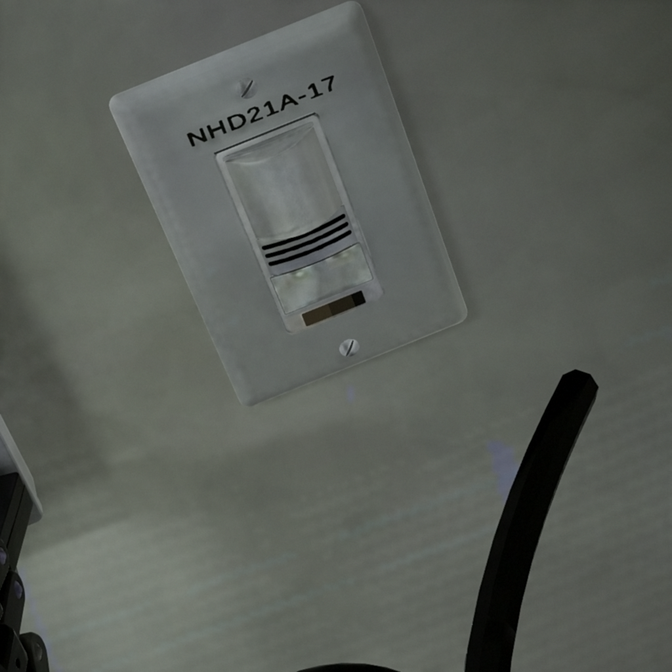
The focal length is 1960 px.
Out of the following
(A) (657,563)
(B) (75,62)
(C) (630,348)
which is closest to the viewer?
(B) (75,62)

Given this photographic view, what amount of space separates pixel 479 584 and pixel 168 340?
0.154 m

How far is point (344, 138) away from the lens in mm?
583

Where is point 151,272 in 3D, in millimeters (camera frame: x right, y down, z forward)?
(-56, -20, 599)

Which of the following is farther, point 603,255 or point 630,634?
point 630,634

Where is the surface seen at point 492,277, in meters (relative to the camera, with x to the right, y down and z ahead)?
(0.050, -0.019, 0.626)

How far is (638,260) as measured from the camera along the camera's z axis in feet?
2.082

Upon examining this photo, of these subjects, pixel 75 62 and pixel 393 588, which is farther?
pixel 393 588

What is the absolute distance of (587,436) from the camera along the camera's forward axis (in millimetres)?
667

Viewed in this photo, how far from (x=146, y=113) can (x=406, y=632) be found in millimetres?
227

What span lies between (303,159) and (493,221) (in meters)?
0.072

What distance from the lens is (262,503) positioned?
0.652 m

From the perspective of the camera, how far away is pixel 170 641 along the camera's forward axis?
0.674m

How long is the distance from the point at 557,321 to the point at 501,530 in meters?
0.456

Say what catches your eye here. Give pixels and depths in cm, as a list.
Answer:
- light switch button (293,296): 60.6 cm

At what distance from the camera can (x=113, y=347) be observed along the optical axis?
61.0 centimetres

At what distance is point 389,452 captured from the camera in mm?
653

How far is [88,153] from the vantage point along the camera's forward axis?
0.575 meters
